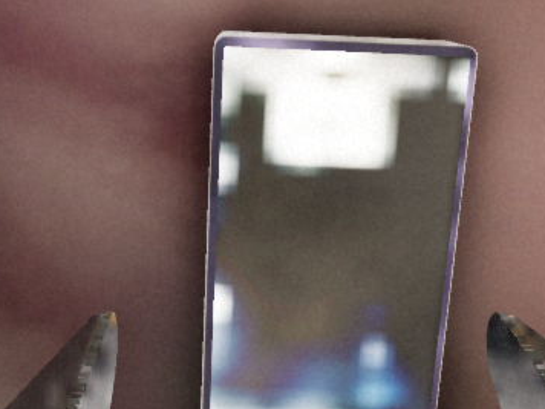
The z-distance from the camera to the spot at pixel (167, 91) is 18 centimetres.
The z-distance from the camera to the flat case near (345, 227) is 17 centimetres.
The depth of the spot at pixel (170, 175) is 19 centimetres.
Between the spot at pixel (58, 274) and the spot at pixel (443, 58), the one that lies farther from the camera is the spot at pixel (58, 274).
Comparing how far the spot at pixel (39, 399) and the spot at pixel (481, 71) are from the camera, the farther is the spot at pixel (481, 71).
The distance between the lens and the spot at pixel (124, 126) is 18 centimetres.
